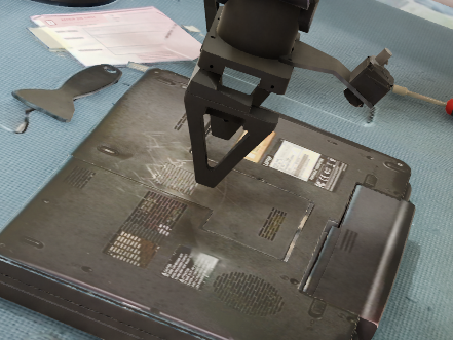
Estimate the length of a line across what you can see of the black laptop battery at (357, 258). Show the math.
Real size ≈ 5.9 cm
Opposite edges: (324, 243), (396, 276)
Apparent size = √((396 − 324)² + (276 − 243)²) = 79 px
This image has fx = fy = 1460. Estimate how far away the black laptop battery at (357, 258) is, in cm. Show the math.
Depth = focal length × real size / apparent size = 1460 × 5.9 / 79 = 109.0 cm
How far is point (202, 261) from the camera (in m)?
1.01
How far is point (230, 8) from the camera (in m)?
1.03
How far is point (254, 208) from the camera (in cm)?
110.0
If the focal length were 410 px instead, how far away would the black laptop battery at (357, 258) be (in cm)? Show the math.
Depth = focal length × real size / apparent size = 410 × 5.9 / 79 = 30.6 cm
